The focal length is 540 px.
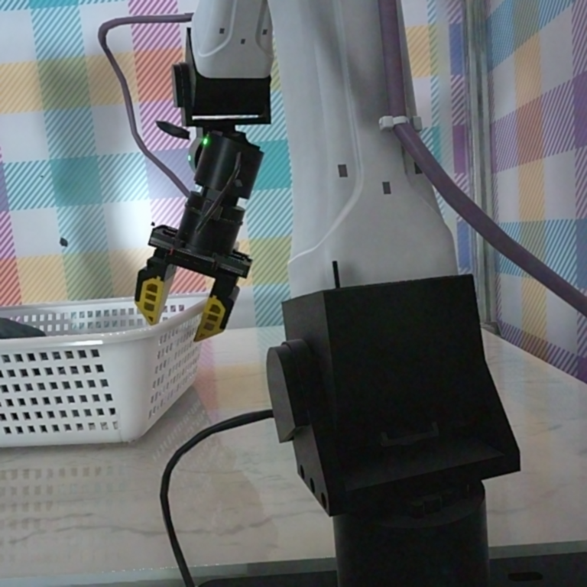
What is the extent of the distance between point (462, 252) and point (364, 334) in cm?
85.4

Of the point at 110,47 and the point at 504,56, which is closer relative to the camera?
the point at 504,56

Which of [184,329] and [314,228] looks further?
[184,329]

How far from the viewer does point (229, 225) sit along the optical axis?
1.663 ft

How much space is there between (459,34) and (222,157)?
681mm

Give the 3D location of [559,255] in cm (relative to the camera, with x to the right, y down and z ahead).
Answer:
(36.7, -5.2, 74.0)

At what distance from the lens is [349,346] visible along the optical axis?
0.200 meters

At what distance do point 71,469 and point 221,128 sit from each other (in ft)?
1.139

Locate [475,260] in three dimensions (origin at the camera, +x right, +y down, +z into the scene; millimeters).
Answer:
(335, -61, 990)

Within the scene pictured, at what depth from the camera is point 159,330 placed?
437mm

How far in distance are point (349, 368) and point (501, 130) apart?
0.837 m

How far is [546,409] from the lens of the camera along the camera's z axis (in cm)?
47.2

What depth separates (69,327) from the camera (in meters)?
0.681

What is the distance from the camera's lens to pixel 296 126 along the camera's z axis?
0.237 m

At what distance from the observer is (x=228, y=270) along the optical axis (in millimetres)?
510

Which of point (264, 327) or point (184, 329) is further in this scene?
point (264, 327)

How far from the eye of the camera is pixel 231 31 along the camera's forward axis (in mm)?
405
